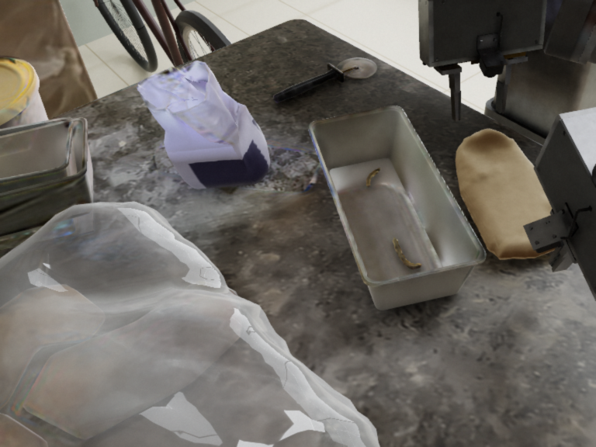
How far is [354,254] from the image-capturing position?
2.059 ft

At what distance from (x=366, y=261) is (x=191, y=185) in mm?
277

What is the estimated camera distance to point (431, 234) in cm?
72.8

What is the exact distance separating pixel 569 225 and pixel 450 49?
1.019 feet

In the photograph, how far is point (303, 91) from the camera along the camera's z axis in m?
0.977

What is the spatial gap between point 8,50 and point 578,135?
2.846ft

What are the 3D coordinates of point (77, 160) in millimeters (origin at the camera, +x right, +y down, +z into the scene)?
(-301, -87, 805)

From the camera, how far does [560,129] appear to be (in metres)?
0.524

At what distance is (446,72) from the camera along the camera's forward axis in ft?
2.511

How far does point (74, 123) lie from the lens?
779mm

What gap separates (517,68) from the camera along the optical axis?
885 millimetres

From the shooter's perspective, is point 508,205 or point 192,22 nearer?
point 508,205

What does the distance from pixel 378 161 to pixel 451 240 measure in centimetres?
20.5

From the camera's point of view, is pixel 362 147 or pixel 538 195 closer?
pixel 538 195

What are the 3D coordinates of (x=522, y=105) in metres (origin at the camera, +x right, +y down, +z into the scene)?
(0.349, -0.182, 0.911)

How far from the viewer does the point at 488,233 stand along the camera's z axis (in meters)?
0.700
